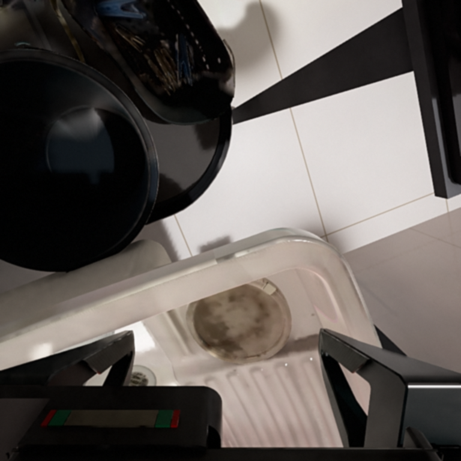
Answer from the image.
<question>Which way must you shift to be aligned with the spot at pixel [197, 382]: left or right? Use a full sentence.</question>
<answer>Horizontally, the spot at pixel [197, 382] is offset from the gripper to the left.</answer>
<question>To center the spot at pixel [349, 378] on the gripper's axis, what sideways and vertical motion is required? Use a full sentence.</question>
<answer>In the tool frame, pointing the fingers straight at the spot at pixel [349, 378] calls for a shift of 4.4 in to the right and 4.2 in down.</answer>
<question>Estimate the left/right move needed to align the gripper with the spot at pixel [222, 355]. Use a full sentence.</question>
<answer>The left/right gap between the gripper fingers and the spot at pixel [222, 355] measures 0.2 in to the left.</answer>
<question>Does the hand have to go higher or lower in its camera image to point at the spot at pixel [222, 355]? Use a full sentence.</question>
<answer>For pointing at the spot at pixel [222, 355], the required shift in the wrist image is down.</answer>
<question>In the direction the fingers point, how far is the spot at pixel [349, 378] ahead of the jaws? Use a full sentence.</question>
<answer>The gripper's remaining advance to be level with the spot at pixel [349, 378] is 4.4 in.</answer>
